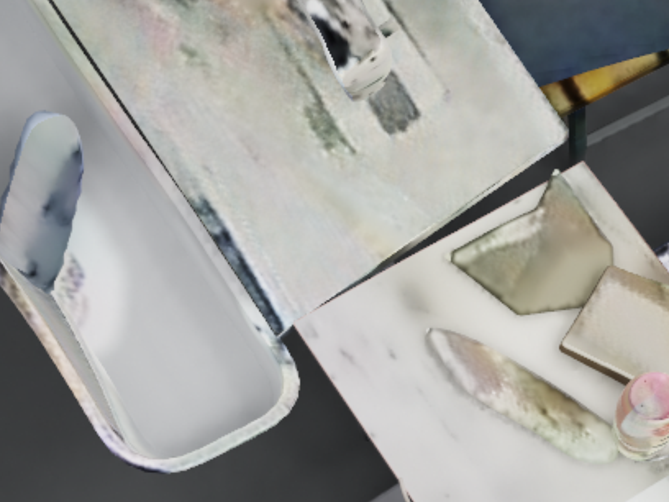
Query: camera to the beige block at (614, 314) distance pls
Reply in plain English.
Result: That's 4.25 m.
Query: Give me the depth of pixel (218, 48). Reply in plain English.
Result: Looks like 4.47 m.
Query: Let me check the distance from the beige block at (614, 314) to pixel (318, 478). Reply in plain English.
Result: 0.92 m
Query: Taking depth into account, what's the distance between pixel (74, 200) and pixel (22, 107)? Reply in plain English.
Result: approx 0.22 m
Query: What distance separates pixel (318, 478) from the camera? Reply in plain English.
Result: Its depth is about 5.01 m.
